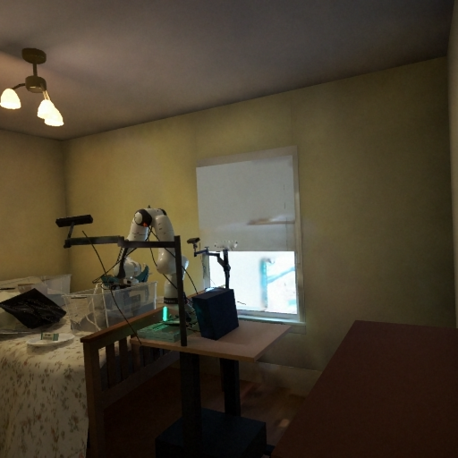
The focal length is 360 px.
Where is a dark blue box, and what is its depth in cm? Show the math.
Position in the image: (222, 311)
Edge pixels: (211, 289), (223, 336)
Span in the image = sqrt((223 - 211)**2 + (336 - 289)**2) = 49 px
Actual span ~ 26.0 cm
Distance from the camera = focal length * actual span / span in the image = 360 * 26.0 / 49 = 191.0 cm
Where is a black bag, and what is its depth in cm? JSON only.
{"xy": [47, 312], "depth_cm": 255.2}
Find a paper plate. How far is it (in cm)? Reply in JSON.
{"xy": [68, 336], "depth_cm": 218.8}
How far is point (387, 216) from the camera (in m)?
2.67
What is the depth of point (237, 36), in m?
2.06
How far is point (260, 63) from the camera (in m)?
2.43
